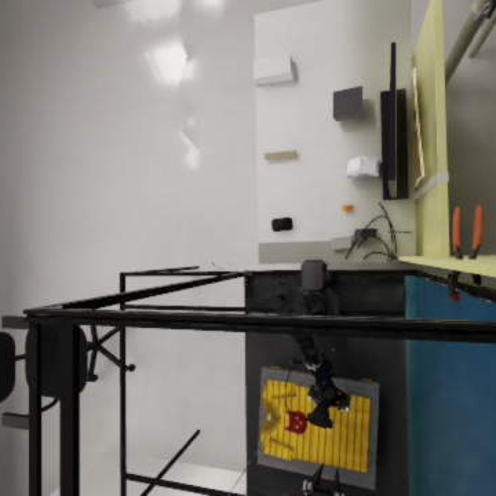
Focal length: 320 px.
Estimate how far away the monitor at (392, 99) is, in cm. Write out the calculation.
Physical span ~ 53.6 cm
Edges: (391, 42), (395, 199)
Span in pixels = sqrt((395 - 391)**2 + (199 - 42)**2) = 157 px
Depth = focal length * physical span / span in pixels = 320 * 53.6 / 157 = 109.2 cm
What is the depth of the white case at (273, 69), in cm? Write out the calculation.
Physical span ~ 18.0 cm
Edges: (253, 73), (293, 66)
Span in pixels = sqrt((293 - 253)**2 + (73 - 66)**2) = 41 px
Depth = focal length * physical span / span in pixels = 320 * 18.0 / 41 = 140.5 cm
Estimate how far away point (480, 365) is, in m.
0.636
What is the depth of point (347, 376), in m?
1.354
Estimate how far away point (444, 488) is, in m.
0.918
